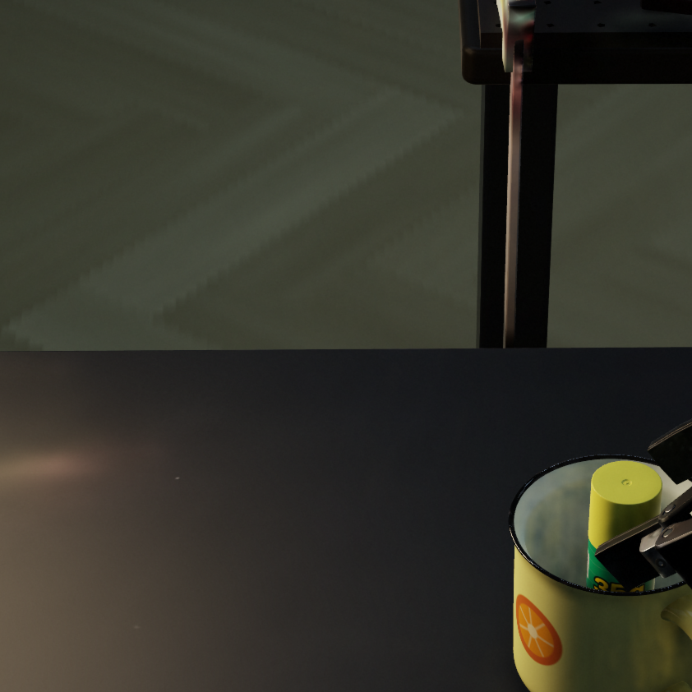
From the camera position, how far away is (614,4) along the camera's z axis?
53.39 inches

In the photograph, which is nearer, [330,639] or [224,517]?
[330,639]

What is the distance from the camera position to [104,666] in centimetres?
104.4

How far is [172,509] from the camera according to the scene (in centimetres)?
113.6

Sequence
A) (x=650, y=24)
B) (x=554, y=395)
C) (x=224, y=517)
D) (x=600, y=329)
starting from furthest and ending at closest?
(x=600, y=329) > (x=650, y=24) > (x=554, y=395) > (x=224, y=517)

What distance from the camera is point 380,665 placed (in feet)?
3.41

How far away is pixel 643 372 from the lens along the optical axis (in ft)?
4.02

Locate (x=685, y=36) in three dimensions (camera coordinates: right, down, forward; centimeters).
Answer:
(19.8, -18.1, 132.7)

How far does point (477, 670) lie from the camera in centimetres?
103.7

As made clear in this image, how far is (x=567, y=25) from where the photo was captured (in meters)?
1.33

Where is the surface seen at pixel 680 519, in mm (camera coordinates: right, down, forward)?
(131, 68, 886)

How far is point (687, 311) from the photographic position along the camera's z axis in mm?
2582

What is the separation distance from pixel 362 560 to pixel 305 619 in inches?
1.98

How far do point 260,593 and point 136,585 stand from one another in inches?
2.34

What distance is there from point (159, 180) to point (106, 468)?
1.70 metres

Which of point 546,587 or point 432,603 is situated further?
point 432,603

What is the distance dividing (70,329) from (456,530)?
4.927 feet

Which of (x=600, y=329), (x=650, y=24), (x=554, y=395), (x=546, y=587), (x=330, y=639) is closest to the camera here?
(x=546, y=587)

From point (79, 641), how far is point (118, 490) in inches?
4.43

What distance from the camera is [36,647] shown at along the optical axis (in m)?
1.05

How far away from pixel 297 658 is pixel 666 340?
1.54 metres

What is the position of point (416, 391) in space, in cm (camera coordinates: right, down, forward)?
(3.8, 2.4, 121.5)
